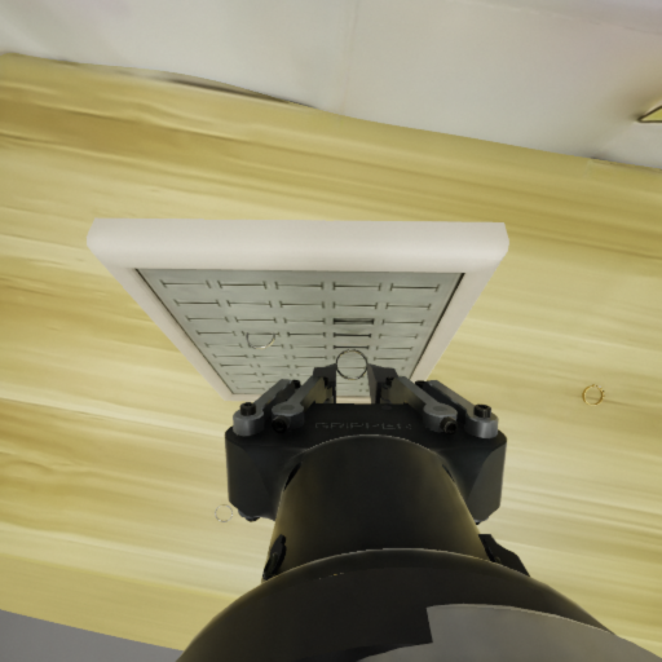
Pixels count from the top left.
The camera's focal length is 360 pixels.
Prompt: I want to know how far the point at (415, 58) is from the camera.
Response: 0.286 m.

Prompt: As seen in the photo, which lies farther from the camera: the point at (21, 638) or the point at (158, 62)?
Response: The point at (21, 638).

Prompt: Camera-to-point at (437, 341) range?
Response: 0.240 m.

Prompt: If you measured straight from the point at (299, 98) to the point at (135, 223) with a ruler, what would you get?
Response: 0.265 m.

